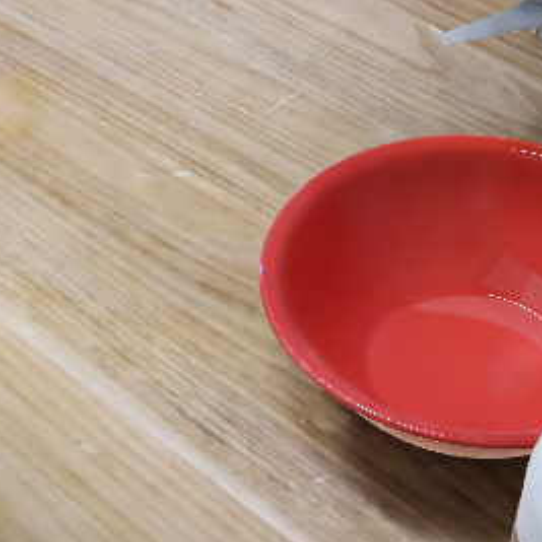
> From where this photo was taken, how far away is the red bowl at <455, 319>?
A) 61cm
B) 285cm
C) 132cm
A)
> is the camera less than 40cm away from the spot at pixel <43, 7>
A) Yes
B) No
B)
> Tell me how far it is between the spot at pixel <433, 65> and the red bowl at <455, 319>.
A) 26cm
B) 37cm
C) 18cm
C)
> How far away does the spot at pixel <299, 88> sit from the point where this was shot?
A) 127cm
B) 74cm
B)
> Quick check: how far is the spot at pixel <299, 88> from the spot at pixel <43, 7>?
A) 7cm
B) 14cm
B)
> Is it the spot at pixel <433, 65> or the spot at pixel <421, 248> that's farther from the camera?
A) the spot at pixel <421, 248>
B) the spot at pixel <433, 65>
B)
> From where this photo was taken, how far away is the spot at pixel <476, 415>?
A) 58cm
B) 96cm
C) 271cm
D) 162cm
A)
